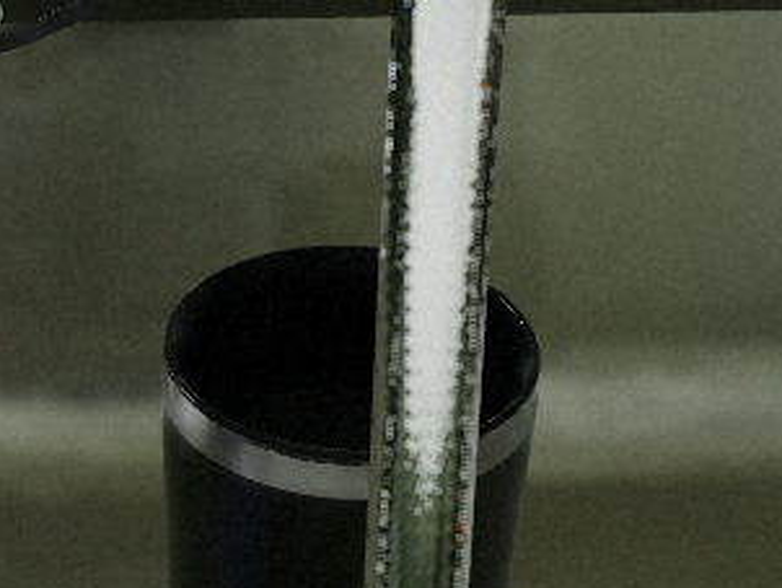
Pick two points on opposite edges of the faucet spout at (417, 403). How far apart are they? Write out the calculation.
Real size ≈ 1.8 cm
Endpoints: (373, 401), (478, 408)
Size in pixels = √((478 - 373)² + (408 - 401)²) = 105 px
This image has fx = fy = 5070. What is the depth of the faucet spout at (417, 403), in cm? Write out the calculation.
Distance = focal length · real size / size in pixels = 5070 · 1.8 / 105 = 86.9 cm
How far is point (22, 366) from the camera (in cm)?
137.9
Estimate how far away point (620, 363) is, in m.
1.400
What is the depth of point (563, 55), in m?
1.349
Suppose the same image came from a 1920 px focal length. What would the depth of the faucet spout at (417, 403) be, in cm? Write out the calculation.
Distance = focal length · real size / size in pixels = 1920 · 1.8 / 105 = 32.9 cm
